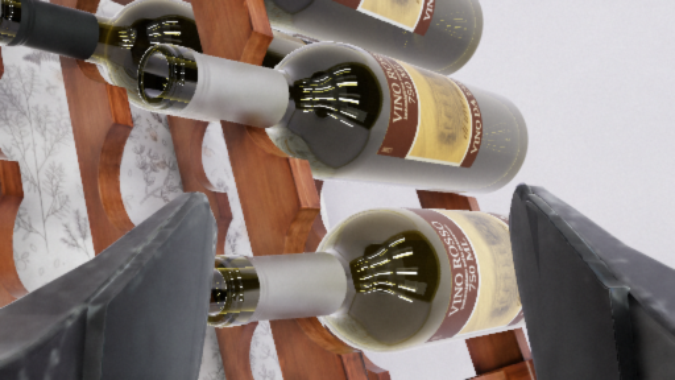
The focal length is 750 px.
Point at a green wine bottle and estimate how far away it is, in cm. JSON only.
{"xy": [404, 304], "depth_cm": 35.1}
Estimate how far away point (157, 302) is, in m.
0.12
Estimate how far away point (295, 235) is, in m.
0.36
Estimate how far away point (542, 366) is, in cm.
13.2
